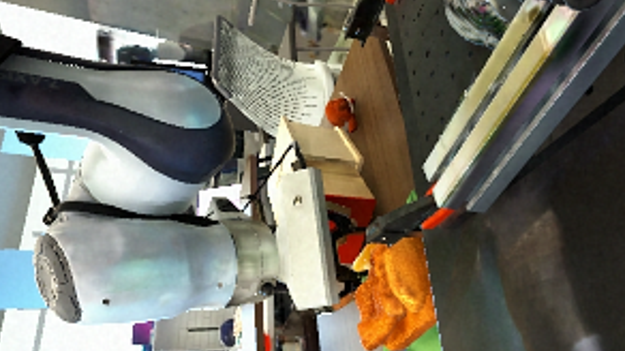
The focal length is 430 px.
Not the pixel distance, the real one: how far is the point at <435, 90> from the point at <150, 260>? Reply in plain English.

Roughly 27.2cm.

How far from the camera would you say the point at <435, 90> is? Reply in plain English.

Depth: 36.9cm.

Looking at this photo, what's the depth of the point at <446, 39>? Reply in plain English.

About 36.3cm from the camera.

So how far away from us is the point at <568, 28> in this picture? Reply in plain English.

It's 18.6cm away.

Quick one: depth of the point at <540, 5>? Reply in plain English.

The point at <540, 5> sits about 20.4cm away.

